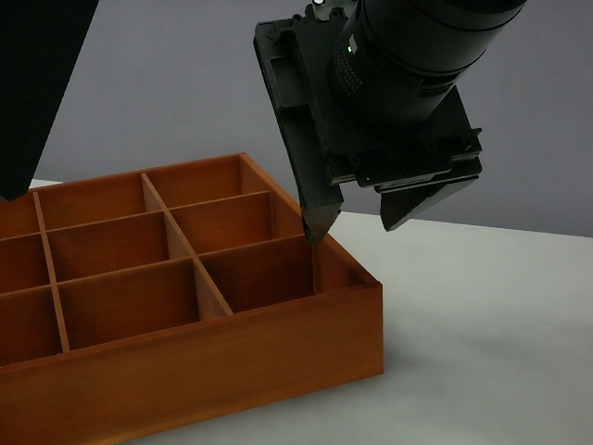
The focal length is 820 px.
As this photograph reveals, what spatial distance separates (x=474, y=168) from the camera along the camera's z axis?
0.420 m

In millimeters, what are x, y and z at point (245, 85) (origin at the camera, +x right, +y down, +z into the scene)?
(-44, -117, 705)

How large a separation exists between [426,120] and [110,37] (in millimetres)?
422

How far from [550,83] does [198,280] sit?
1.010 ft

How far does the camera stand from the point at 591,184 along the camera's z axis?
0.632 meters

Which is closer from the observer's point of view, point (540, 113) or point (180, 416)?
point (180, 416)

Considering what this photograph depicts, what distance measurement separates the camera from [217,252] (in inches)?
19.92

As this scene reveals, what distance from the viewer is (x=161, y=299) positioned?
50.4 cm

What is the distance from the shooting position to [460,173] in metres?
0.417

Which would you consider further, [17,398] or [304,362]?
[304,362]

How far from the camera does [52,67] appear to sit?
4.4 centimetres

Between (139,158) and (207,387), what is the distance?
0.384 m

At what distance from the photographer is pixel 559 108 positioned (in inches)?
24.34

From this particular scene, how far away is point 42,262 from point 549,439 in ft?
1.118

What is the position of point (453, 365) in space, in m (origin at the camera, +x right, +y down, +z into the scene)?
(0.092, 0.084, 0.480)

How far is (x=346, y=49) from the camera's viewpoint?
1.197 ft

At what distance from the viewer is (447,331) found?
0.515 m

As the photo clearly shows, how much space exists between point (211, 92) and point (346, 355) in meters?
0.336

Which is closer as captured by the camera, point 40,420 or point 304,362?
point 40,420

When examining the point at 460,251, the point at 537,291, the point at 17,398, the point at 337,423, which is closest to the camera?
the point at 17,398

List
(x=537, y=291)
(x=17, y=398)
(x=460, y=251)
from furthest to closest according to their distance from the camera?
(x=460, y=251)
(x=537, y=291)
(x=17, y=398)

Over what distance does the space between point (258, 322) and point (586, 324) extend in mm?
218

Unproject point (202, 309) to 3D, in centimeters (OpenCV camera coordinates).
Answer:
(-5.7, 5.3, 50.2)
